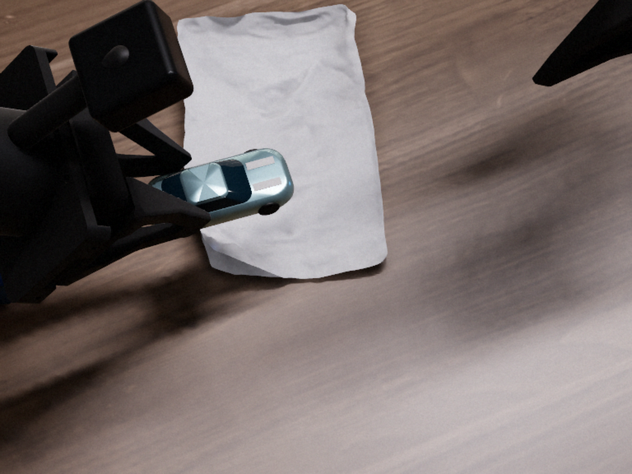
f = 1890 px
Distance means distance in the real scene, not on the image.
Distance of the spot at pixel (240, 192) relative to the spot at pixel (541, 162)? 19 centimetres.
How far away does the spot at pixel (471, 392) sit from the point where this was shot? 97 centimetres.
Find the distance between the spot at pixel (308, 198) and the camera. 101 centimetres.
